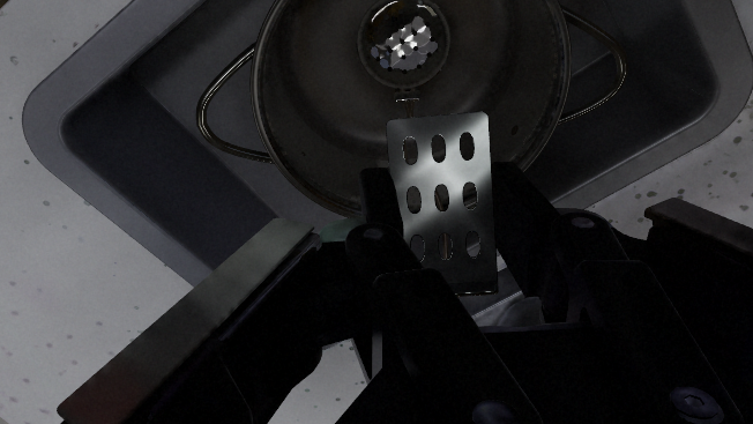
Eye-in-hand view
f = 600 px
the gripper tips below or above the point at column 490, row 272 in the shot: Above.
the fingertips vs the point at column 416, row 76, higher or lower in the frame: Lower.
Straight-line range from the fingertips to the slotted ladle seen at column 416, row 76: 129 mm.
